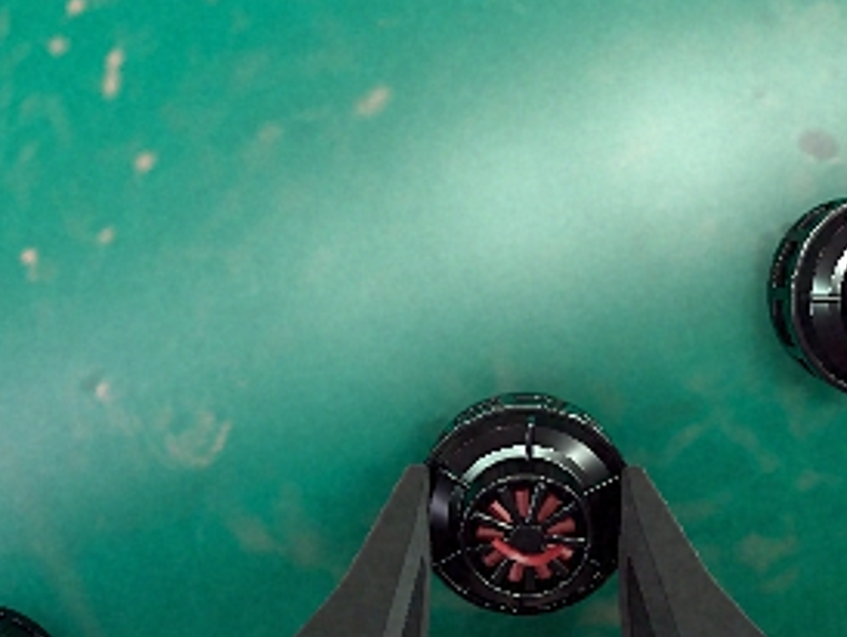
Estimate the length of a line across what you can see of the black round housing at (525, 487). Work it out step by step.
Actual size ≈ 4.0 cm
Edge pixels: (525, 393), (525, 615)
Apparent size = 615 − 393 = 222 px
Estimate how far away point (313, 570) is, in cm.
16.0
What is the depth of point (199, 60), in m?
0.141
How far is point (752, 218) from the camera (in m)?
0.149
